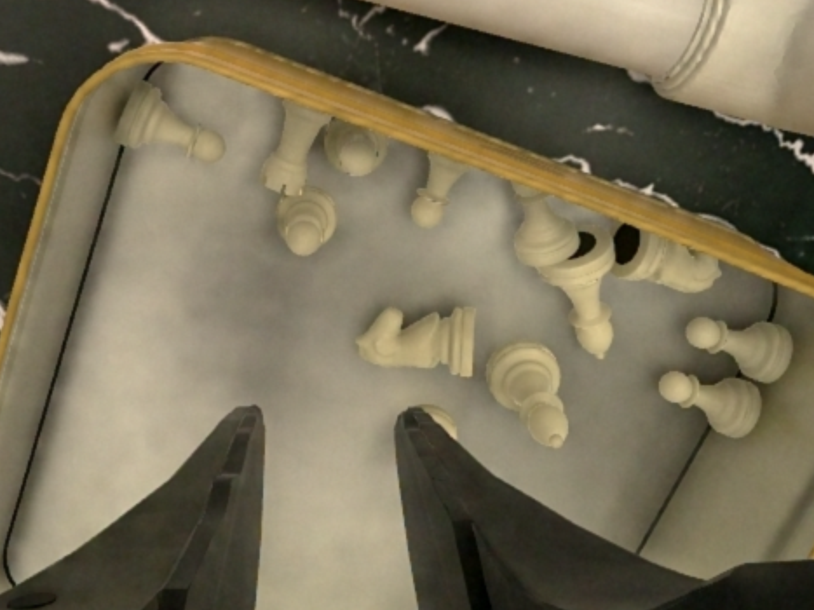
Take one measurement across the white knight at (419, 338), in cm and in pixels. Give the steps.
Physical size: about 3.1 cm
Edge pixels: (360, 336), (474, 341)
Size in the image = sqrt((474 - 360)^2 + (341 - 336)^2) = 114 px
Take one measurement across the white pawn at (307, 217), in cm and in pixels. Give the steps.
Physical size: about 1.6 cm
Edge pixels: (281, 235), (333, 200)
Size in the image = sqrt((333 - 281)^2 + (235 - 200)^2) = 63 px
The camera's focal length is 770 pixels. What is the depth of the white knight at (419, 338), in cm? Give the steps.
Depth = focal length * physical size / size in the image = 770 * 3.1 / 114 = 20.9 cm
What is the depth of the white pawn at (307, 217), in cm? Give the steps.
Depth = focal length * physical size / size in the image = 770 * 1.6 / 63 = 19.6 cm
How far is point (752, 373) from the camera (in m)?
0.206
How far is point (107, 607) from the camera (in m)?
0.067
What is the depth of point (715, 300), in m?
0.212
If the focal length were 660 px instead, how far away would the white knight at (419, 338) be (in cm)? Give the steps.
Depth = focal length * physical size / size in the image = 660 * 3.1 / 114 = 17.9 cm
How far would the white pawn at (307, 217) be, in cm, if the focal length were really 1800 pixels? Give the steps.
Depth = focal length * physical size / size in the image = 1800 * 1.6 / 63 = 45.7 cm
